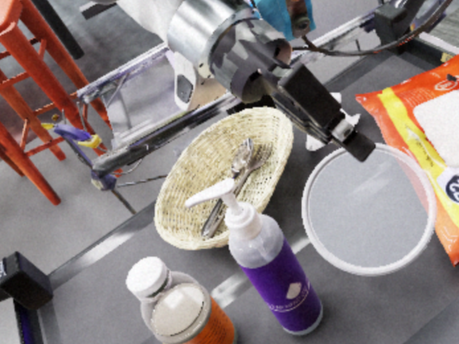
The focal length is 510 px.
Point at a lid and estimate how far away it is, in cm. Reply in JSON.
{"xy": [359, 234], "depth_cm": 45.7}
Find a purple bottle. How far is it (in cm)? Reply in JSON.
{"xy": [271, 269], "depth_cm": 43.8}
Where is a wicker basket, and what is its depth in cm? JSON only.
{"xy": [287, 138], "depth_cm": 65.1}
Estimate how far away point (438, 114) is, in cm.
60.0
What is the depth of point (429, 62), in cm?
75.3
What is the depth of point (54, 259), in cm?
195.0
